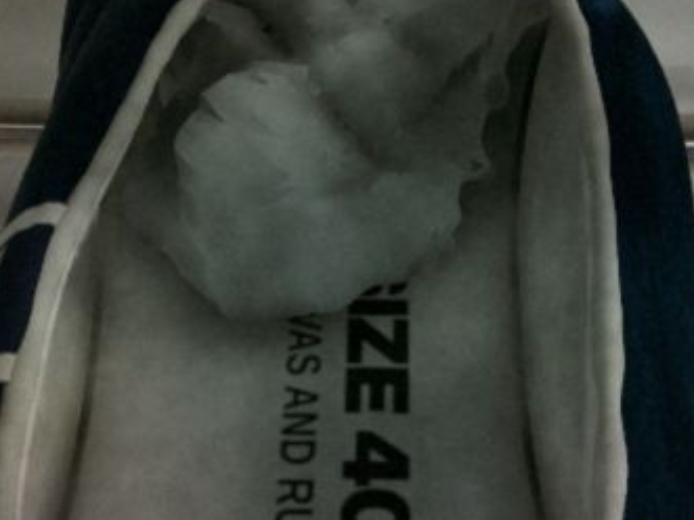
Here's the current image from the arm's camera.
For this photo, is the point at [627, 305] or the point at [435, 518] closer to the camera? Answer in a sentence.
Pretty sure it's the point at [627, 305].

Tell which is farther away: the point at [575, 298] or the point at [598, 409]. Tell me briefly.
The point at [575, 298], by depth.

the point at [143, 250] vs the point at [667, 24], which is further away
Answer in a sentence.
The point at [667, 24] lies farther out.

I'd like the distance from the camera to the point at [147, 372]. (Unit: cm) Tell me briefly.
Around 13 centimeters.

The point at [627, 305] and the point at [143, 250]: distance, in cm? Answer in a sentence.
The distance is about 8 centimeters.

